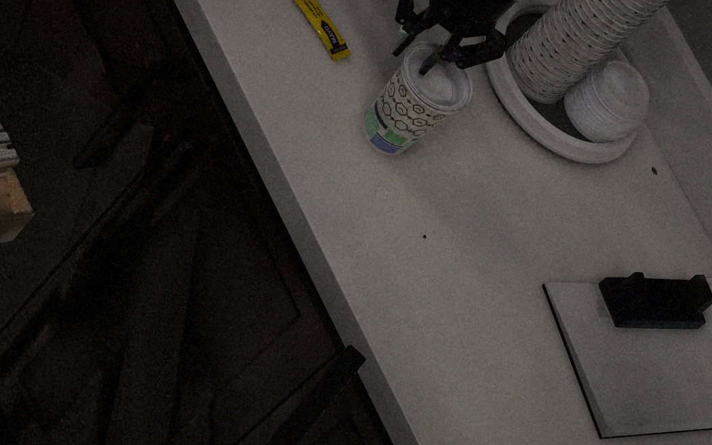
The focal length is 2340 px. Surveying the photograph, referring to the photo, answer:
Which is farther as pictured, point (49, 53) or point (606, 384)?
point (49, 53)

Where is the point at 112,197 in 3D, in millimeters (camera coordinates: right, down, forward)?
(-299, -31, 2882)

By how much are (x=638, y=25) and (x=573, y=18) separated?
7.6 centimetres

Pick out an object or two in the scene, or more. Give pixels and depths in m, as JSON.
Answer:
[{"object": "white board", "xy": [625, 365], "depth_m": 2.718}, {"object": "white ribbed cylinder", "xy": [607, 90], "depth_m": 2.829}, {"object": "patterned paper cup", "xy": [393, 131], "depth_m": 2.653}]

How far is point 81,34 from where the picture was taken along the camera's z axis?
2.891 meters

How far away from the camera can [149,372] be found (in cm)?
289.7

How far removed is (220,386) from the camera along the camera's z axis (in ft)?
9.164

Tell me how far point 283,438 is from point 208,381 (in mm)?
731

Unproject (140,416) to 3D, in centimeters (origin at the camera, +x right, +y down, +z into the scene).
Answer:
(-27.0, 24.2, 292.7)

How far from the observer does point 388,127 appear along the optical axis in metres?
2.654

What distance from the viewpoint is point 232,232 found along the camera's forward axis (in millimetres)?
2729

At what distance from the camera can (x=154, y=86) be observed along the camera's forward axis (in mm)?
2796

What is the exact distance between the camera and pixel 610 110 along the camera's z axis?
2829 millimetres

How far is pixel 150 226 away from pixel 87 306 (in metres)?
0.198

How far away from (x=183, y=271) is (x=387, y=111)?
347 mm

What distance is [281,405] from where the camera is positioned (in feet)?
8.855
